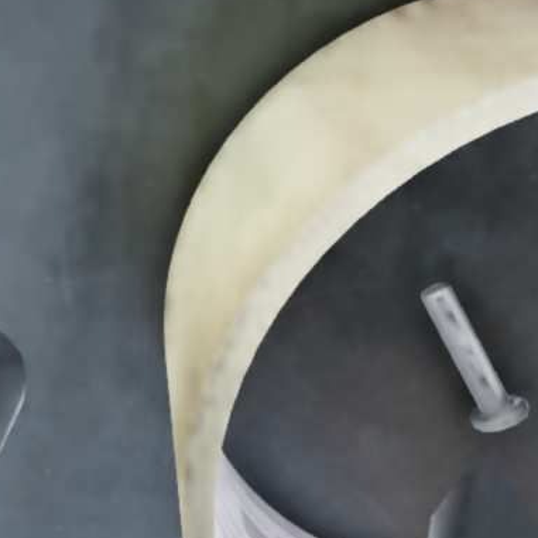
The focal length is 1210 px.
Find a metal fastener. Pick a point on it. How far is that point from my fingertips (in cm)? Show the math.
Where the fingertips would meet: at (207, 535), depth ≈ 11.2 cm
Metal fastener: at (493, 398), depth ≈ 16.2 cm
Forward = object depth - fingertip depth = 16.2 - 11.2 = 5.0 cm
Right of the fingertips ≈ 4.2 cm
Down from the fingertips ≈ -0.8 cm
Straight-line distance = √(forward² + right² + down²) = √(5.0² + 4.2² + (-0.8)²) = 6.6 cm
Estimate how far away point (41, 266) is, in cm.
16.1
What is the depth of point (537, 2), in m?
0.131
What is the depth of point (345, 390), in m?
0.167
